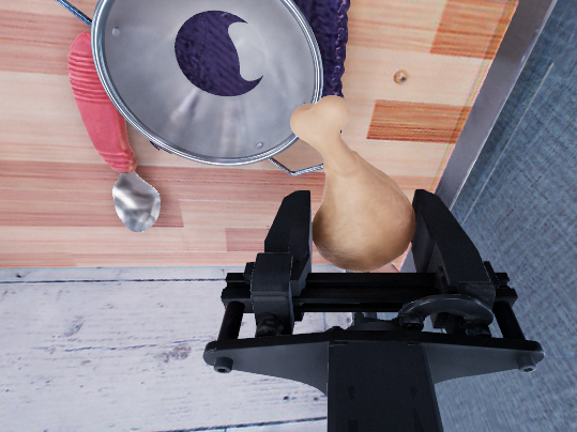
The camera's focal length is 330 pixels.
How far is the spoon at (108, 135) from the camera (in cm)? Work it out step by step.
Physical span: about 12.5 cm
Edge pixels: (70, 46), (148, 228)
Apparent span = sqrt((148 - 70)^2 + (228 - 46)^2) = 198 px
Distance = focal length * physical span / apparent span = 330 * 12.5 / 198 = 20.8 cm
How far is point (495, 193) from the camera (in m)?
0.29
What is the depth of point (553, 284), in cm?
22.4
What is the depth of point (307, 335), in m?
0.10
